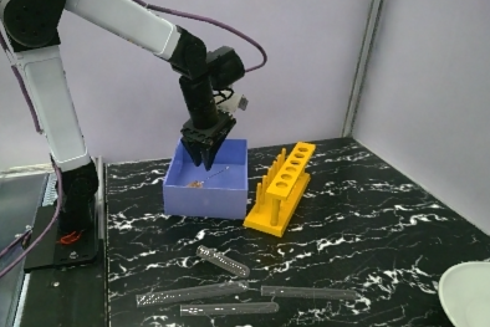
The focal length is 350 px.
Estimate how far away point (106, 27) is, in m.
0.53
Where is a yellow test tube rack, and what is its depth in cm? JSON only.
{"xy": [289, 188], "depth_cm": 65.0}
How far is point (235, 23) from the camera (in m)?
0.86
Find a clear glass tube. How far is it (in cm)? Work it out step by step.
Location: (168, 296)
Edges: (136, 301), (248, 285)
Apparent span = sqrt((248 - 136)**2 + (301 - 285)**2) = 113 px
Physical span ~ 17.4 cm
Distance = focal length * physical span / apparent span = 350 * 17.4 / 113 = 53.9 cm
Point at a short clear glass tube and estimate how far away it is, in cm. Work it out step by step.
Location: (241, 267)
Edges: (197, 249), (249, 274)
Apparent span = sqrt((249 - 197)**2 + (274 - 249)**2) = 58 px
Physical span ~ 10.0 cm
Distance = focal length * physical span / apparent span = 350 * 10.0 / 58 = 60.3 cm
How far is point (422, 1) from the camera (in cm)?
79.4
